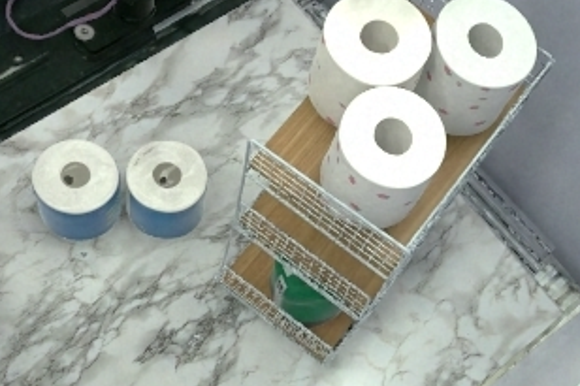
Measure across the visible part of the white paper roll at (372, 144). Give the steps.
Real size ≈ 10.5 cm
Opposite edges: (339, 122), (429, 182)
Apparent size = √((429 − 339)² + (182 − 122)²) = 108 px
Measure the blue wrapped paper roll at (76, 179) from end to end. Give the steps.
Real size ≈ 14.3 cm
Opposite edges: (76, 139), (76, 240)
Apparent size = 240 − 139 = 101 px
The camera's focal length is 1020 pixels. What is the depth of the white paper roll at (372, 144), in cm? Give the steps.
Distance = focal length × real size / apparent size = 1020 × 10.5 / 108 = 99.2 cm
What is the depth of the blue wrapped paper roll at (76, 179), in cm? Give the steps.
Distance = focal length × real size / apparent size = 1020 × 14.3 / 101 = 144.4 cm
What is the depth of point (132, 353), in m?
1.396
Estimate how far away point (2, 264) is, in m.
1.403
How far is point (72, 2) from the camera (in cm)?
157.2
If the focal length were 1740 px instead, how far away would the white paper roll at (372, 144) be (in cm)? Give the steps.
Distance = focal length × real size / apparent size = 1740 × 10.5 / 108 = 169.2 cm
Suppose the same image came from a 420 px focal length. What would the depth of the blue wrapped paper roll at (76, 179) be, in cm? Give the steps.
Distance = focal length × real size / apparent size = 420 × 14.3 / 101 = 59.5 cm
